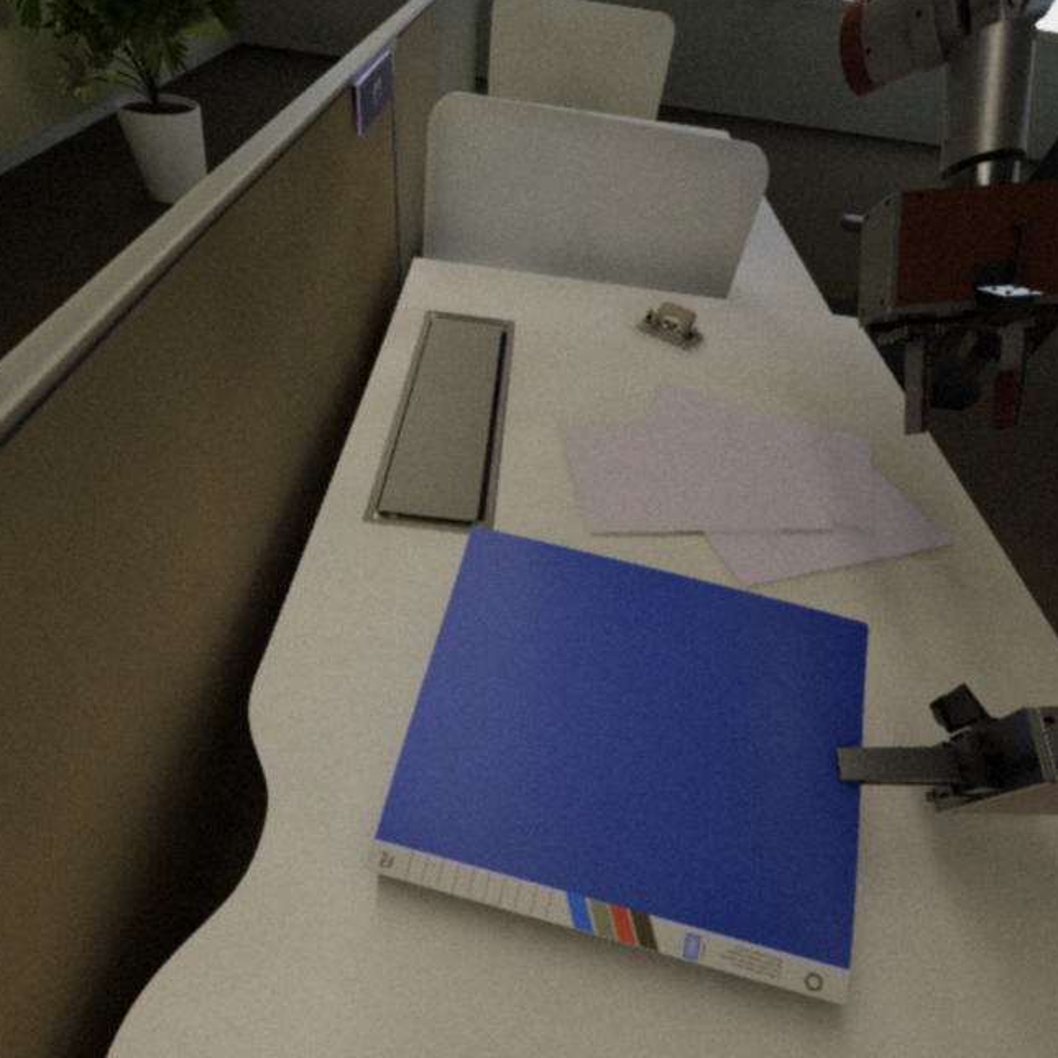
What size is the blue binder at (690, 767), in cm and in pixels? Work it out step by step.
Actual span ≈ 31.2 cm
Endpoints: (420, 691), (858, 815)
Span in the image = sqrt((858 - 420)^2 + (815 - 691)^2) = 455 px
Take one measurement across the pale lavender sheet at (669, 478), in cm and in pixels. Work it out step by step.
Actual span ≈ 29.4 cm
Endpoints: (575, 478), (802, 478)
Span in the image = 802 - 575 = 227 px
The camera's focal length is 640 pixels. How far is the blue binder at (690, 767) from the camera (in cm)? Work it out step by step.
Depth = focal length * actual span / span in the image = 640 * 31.2 / 455 = 43.9 cm
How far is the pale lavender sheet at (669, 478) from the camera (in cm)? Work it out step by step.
Depth = focal length * actual span / span in the image = 640 * 29.4 / 227 = 82.9 cm
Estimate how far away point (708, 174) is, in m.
1.02
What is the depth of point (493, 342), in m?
0.96
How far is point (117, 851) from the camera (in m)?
0.42
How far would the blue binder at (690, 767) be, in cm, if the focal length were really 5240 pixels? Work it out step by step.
Depth = focal length * actual span / span in the image = 5240 * 31.2 / 455 = 359.3 cm
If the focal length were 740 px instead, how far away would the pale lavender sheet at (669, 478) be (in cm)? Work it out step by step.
Depth = focal length * actual span / span in the image = 740 * 29.4 / 227 = 95.8 cm
